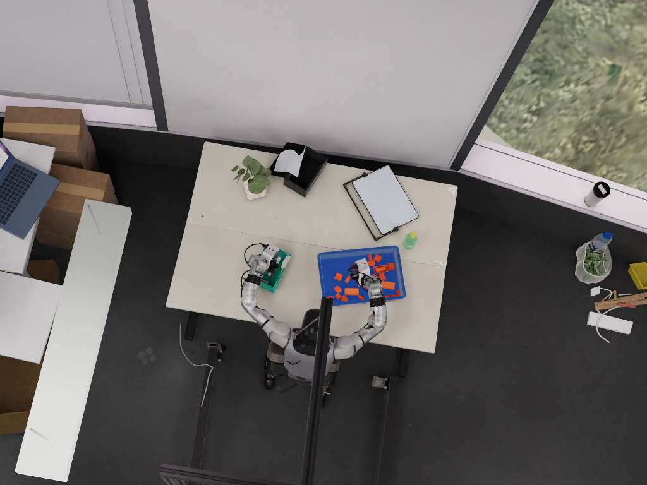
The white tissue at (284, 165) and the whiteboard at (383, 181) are 0.5 metres apart.
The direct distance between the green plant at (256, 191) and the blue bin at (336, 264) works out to 0.5 metres.
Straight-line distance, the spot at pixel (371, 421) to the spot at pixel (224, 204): 1.4 metres.
